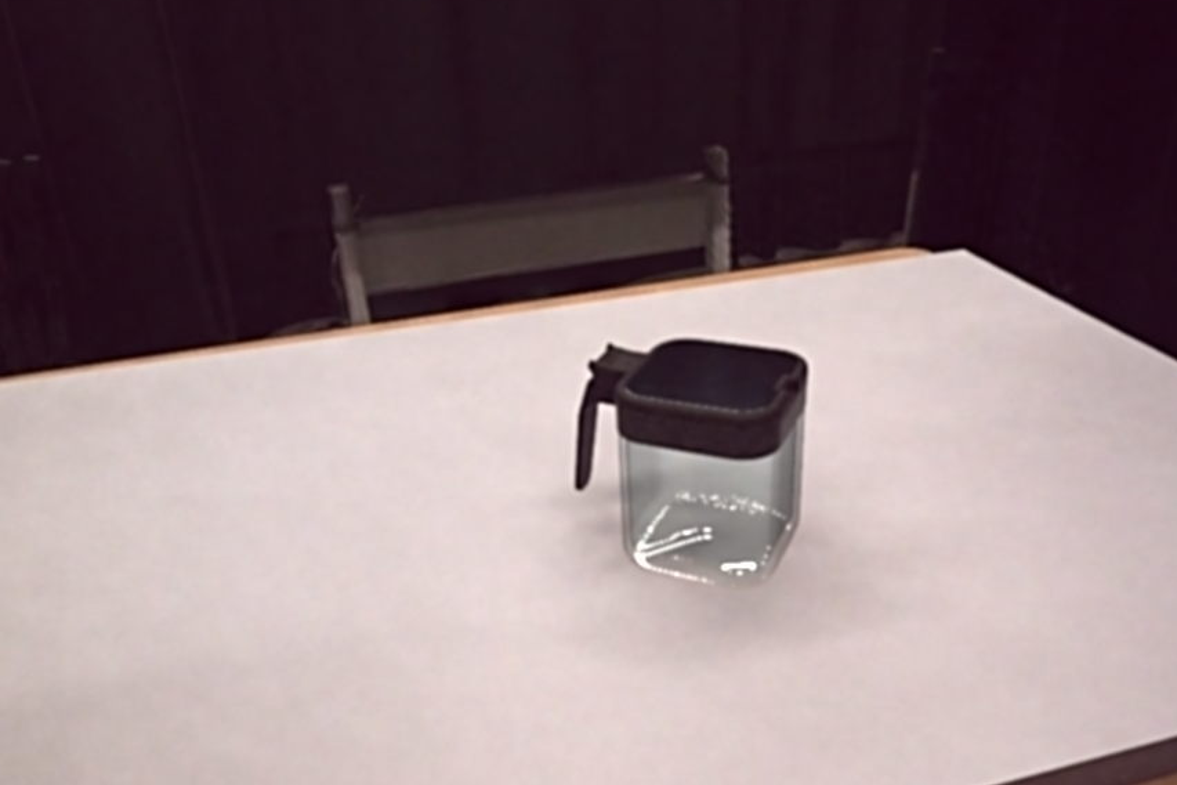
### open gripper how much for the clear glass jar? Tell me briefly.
Roughly 10.8 cm.

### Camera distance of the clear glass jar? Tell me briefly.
It's about 45.0 cm away.

